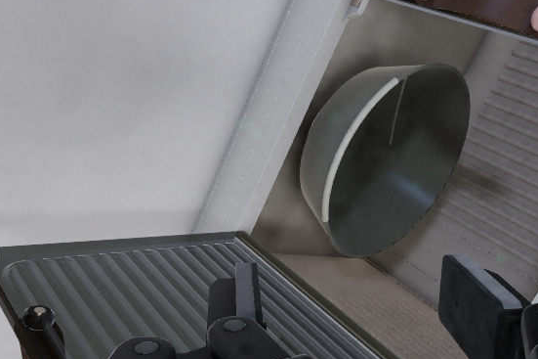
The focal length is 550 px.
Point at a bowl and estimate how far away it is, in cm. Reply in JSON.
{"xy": [424, 112], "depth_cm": 50.5}
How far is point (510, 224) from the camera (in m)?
0.546
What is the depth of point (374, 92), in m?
0.399
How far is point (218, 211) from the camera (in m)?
0.442
